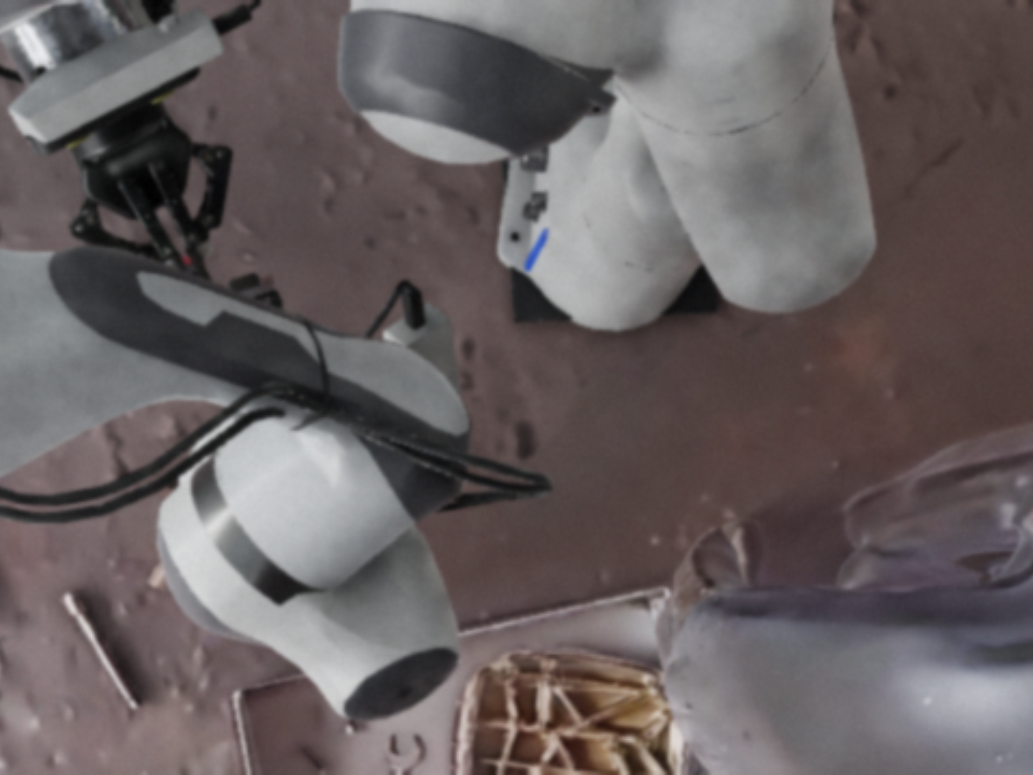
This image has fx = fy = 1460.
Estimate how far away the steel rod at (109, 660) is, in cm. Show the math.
Actual size ≈ 10.3 cm
Endpoints: (66, 594), (139, 704)
Apparent size = √((139 − 66)² + (704 − 594)²) = 132 px
Depth = focal length × actual size / apparent size = 1460 × 10.3 / 132 = 113.9 cm
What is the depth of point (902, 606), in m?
0.728
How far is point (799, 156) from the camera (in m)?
0.786
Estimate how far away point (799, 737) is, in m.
0.758
